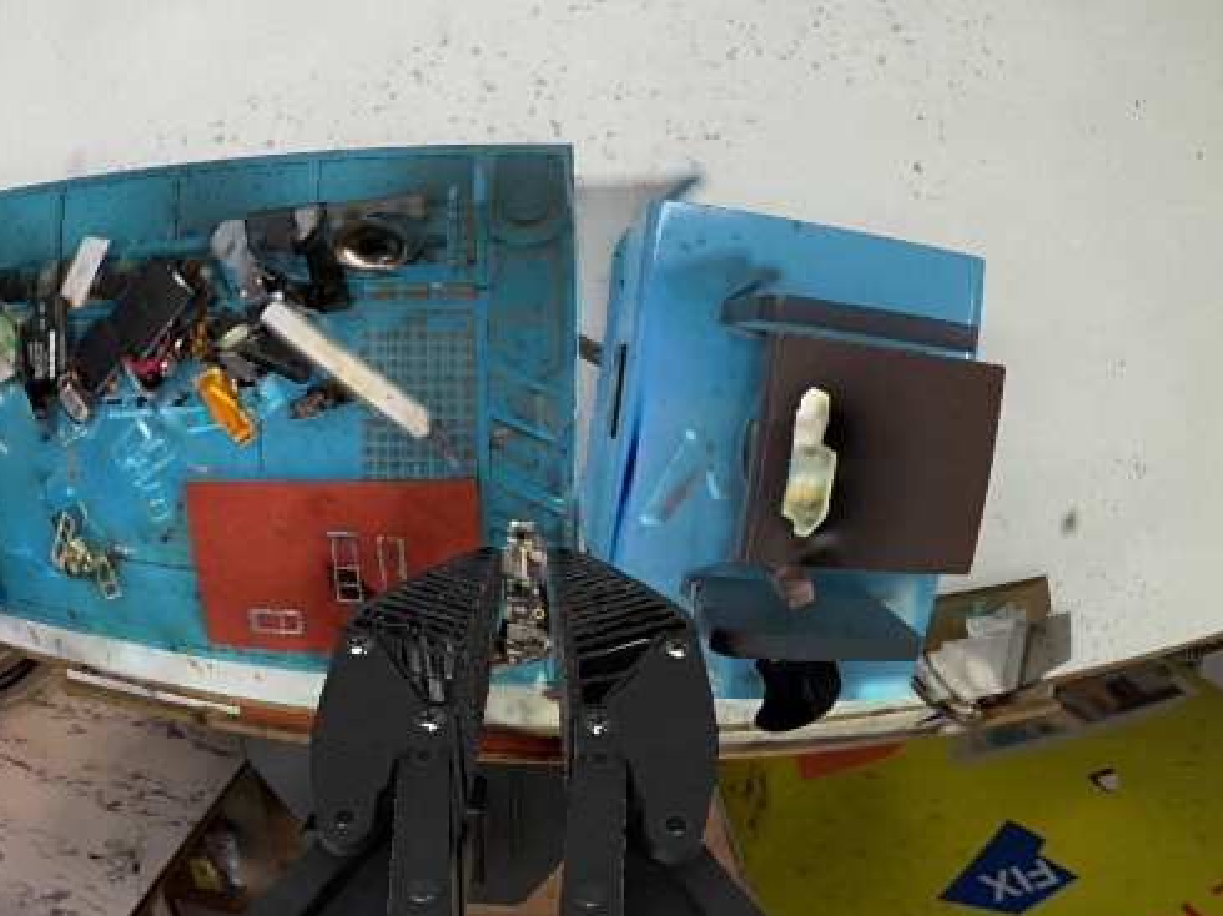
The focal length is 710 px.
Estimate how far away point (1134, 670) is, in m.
0.881
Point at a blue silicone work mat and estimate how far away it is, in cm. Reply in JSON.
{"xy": [453, 325], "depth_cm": 36.8}
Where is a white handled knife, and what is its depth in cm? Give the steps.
Position in the image: (288, 328)
Edges: (267, 308), (456, 451)
Apparent span = √((456 - 267)² + (451 - 308)²) = 237 px
Physical span ≈ 12.9 cm
Distance = focal length × physical span / apparent span = 710 × 12.9 / 237 = 38.6 cm
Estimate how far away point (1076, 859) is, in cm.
50.3
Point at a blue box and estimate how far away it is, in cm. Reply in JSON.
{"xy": [690, 328], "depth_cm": 27.5}
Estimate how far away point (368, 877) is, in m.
0.083
